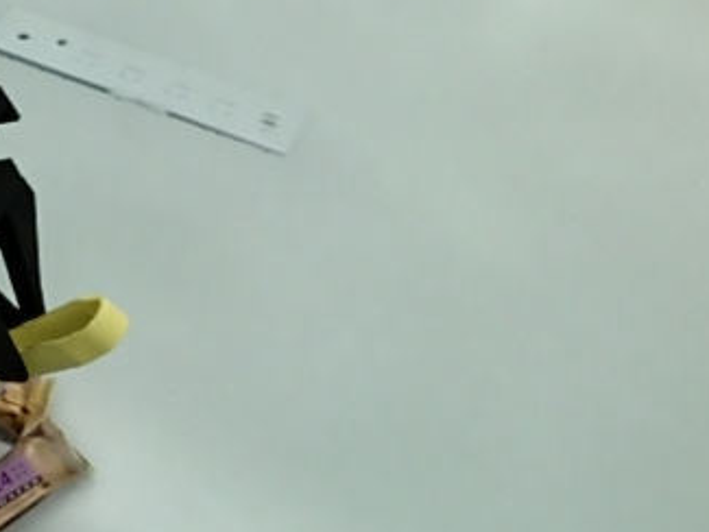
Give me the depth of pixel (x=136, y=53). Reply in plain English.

I'd say 0.608 m.

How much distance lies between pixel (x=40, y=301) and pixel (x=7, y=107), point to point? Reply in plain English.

roughly 0.080 m

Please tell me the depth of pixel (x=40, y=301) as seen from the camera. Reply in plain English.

Around 0.260 m.

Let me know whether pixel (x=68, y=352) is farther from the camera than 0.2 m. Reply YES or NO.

YES

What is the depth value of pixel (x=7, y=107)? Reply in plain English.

Depth: 0.228 m.

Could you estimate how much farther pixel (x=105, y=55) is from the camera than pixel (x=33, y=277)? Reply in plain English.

Something like 0.342 m.

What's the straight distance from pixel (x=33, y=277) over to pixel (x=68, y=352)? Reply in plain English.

Close to 0.035 m.

